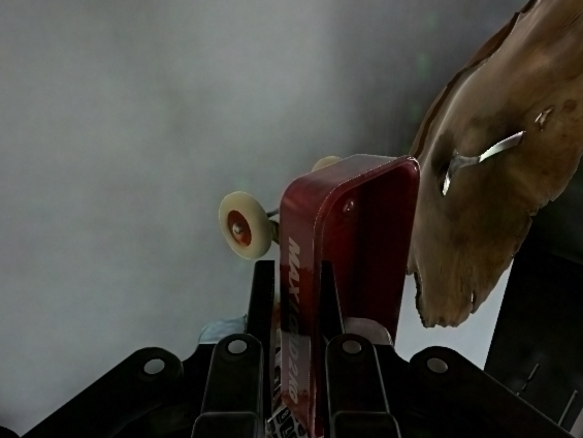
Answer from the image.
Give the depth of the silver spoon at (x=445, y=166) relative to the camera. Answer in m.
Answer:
Estimated at 0.285m.
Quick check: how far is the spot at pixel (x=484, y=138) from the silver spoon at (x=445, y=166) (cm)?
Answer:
About 9.9cm, straight-line.
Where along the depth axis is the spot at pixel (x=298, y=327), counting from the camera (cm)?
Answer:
It's roughly 13.1cm from the lens.
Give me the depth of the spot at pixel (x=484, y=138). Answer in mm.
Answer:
Roughly 358mm from the viewpoint.
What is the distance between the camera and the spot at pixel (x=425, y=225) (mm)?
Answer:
Depth: 296mm.
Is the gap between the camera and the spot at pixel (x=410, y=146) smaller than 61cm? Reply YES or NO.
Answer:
YES
